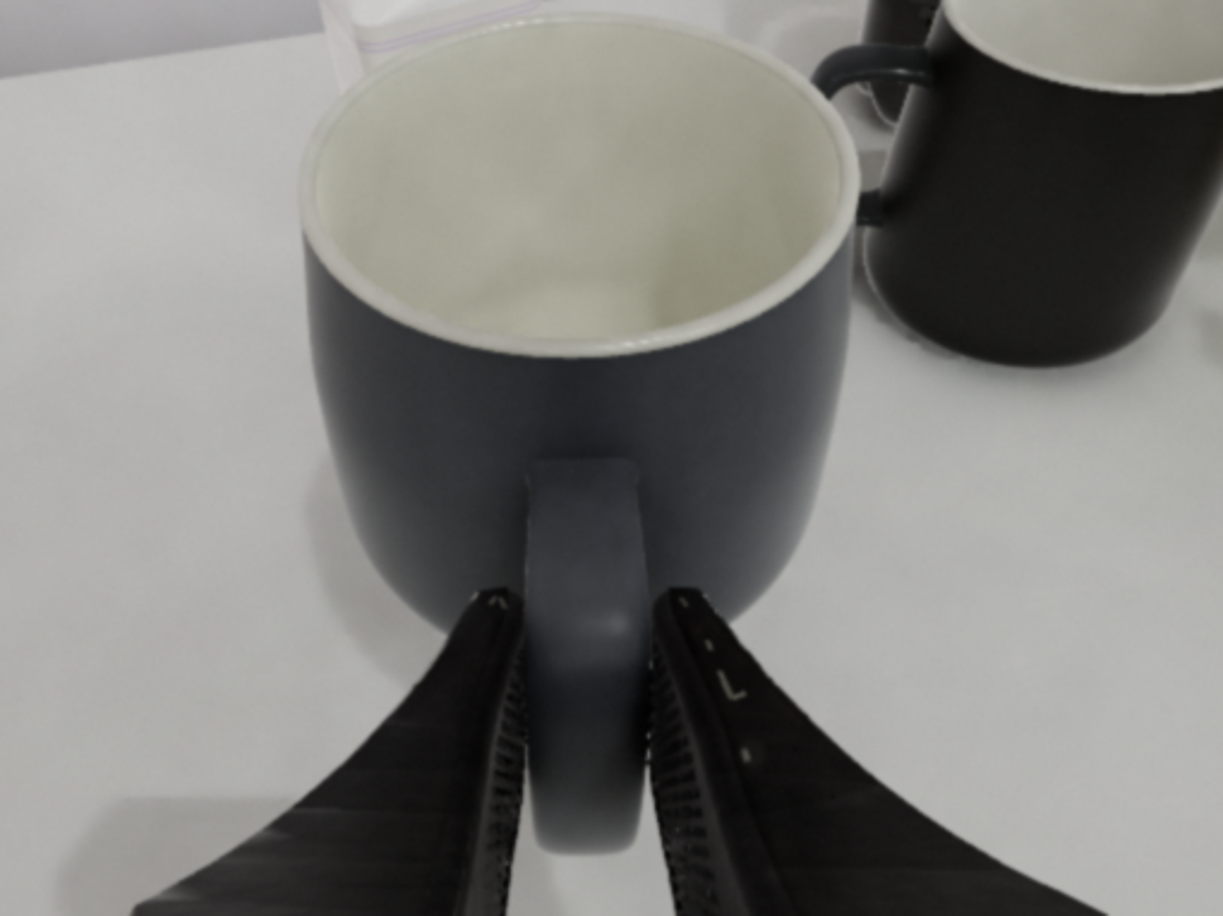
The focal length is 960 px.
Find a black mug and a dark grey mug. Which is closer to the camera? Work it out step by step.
Black mug: pixel (1077, 240), depth ≈ 25.5 cm
Dark grey mug: pixel (564, 197), depth ≈ 19.2 cm
Compare the depths: 19.2 < 25.5
Closer to the camera: dark grey mug
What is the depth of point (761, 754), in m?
0.083
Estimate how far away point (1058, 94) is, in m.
0.233
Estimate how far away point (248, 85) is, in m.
0.433
